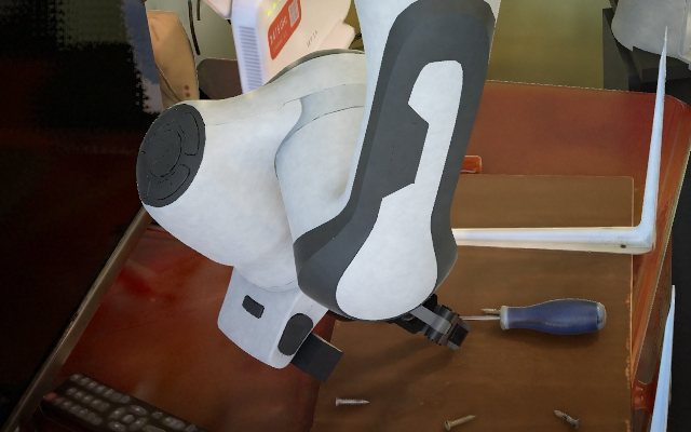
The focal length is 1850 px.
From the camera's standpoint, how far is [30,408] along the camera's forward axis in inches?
53.67

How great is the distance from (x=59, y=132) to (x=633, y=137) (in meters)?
0.568

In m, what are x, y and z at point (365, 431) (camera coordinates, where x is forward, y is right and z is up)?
(1.361, 0.015, -0.159)

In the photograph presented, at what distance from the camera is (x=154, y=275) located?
158.2cm

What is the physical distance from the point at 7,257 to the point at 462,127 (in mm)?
416

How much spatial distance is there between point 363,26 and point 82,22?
0.446 m

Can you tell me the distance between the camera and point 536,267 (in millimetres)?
1509

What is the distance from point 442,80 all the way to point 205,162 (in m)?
0.198

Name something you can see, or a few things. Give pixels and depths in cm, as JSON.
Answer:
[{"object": "blue handled screwdriver", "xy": [560, 315], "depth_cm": 141.7}]

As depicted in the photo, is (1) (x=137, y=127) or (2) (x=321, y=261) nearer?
(2) (x=321, y=261)

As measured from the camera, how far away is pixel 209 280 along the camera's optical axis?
1.569 meters

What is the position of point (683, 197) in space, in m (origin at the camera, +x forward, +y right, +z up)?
(1.873, 0.343, 0.019)

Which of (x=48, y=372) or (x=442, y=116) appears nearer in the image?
(x=442, y=116)

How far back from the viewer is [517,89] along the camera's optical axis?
178.4 centimetres

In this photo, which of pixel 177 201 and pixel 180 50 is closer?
pixel 177 201

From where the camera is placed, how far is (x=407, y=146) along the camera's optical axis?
1.045m

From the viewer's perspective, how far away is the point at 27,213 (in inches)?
52.91

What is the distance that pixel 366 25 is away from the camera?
1.019m
